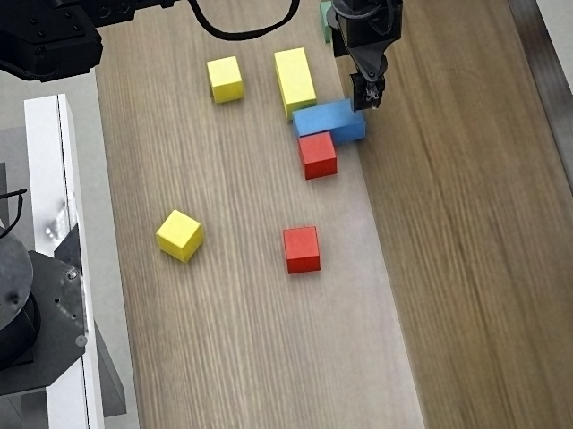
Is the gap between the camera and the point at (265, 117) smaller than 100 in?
yep
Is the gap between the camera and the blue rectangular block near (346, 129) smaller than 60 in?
yep
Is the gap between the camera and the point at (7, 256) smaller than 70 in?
yep
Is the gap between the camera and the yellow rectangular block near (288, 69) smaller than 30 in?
nope
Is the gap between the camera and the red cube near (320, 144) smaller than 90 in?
yep
